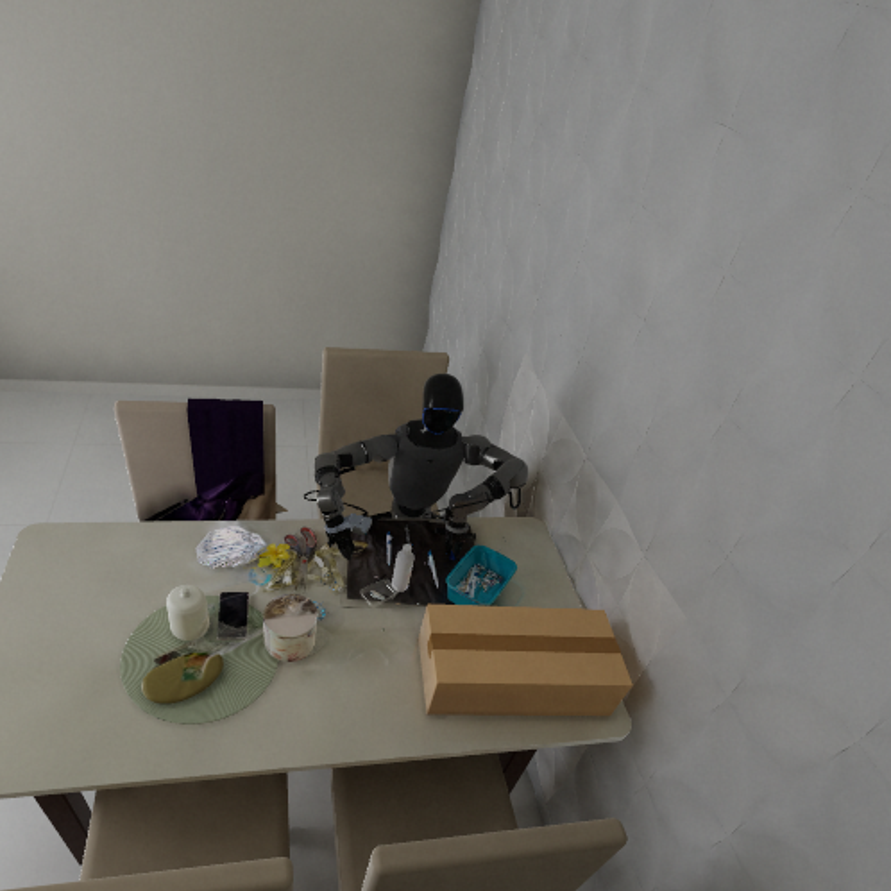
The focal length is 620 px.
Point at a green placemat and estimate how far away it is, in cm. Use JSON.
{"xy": [140, 652], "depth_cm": 153.3}
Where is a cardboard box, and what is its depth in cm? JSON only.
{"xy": [573, 643], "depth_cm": 154.9}
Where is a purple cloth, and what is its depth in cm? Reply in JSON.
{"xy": [217, 432], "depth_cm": 194.7}
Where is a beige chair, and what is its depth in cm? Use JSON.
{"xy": [151, 457], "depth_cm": 198.7}
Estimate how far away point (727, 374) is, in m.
1.258
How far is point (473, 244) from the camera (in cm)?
274.2
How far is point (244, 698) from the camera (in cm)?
148.1
